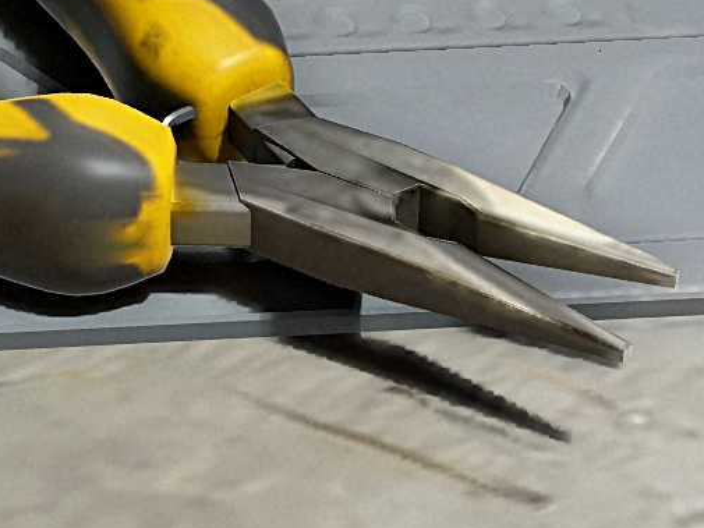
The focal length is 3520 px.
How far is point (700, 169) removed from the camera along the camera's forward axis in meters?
0.375

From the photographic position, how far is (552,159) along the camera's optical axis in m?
0.373

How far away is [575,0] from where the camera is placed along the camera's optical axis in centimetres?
39.7

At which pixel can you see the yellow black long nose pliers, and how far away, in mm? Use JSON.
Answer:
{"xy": [85, 165], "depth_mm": 341}

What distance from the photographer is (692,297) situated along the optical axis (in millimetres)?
359

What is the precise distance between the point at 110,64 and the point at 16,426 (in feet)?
0.144

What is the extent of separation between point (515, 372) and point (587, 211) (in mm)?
25

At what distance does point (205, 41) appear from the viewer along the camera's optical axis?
356 mm

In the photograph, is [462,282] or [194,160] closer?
[462,282]

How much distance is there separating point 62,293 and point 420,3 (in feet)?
0.215

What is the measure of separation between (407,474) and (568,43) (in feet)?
0.221

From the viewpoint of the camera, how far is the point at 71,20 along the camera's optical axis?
375 millimetres

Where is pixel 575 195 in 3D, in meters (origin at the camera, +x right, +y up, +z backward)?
(0.023, 0.007, -0.369)

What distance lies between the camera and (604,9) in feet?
1.298

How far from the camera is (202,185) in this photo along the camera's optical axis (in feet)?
1.139

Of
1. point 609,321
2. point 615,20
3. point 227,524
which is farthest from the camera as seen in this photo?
point 615,20

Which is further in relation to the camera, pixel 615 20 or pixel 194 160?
pixel 615 20

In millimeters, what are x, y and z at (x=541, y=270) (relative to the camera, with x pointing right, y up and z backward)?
(19, -1, -360)
